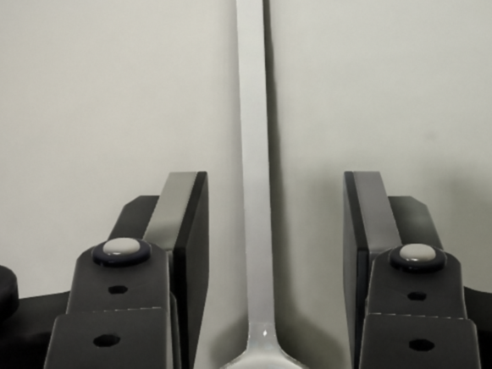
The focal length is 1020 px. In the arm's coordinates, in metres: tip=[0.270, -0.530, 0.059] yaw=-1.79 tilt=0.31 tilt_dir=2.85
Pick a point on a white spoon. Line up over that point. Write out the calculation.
White spoon: pixel (262, 315)
Where the gripper would land: (287, 64)
Error right in the image ≈ -0.006 m
Error up in the image ≈ -0.067 m
Image right, in the arm's axes = (cos(yaw), sin(yaw)) = (cos(-1.79), sin(-1.79)) = (-0.217, -0.976)
Image up, in the arm's axes = (-sin(yaw), cos(yaw)) = (0.976, -0.217)
Move = error right × image right + error up × image up = -0.006 × (-0.217, -0.976) + (-0.067) × (0.976, -0.217) = (-0.064, 0.020) m
Goal = tip + move = (0.270, -0.530) + (-0.064, 0.020) = (0.206, -0.510) m
Distance to move = √((-0.064)² + 0.020²) = 0.067 m
Lined up already (within 0.02 m)? 0.067 ≥ 0.02, so no
